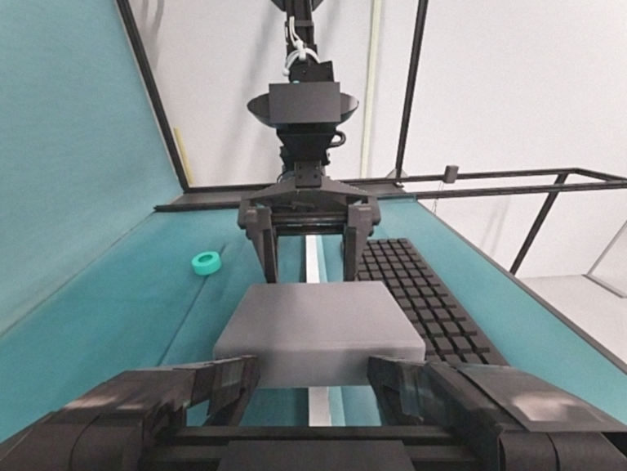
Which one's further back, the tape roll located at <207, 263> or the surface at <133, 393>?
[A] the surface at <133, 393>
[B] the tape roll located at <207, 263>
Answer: B
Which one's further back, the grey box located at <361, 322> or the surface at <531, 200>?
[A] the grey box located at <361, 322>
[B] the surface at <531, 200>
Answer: B
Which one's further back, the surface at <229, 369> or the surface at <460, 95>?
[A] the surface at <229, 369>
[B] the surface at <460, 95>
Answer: B
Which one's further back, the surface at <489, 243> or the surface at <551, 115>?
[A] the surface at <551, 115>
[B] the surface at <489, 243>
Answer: B
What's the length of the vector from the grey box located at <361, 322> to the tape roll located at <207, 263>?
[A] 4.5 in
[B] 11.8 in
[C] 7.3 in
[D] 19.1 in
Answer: B
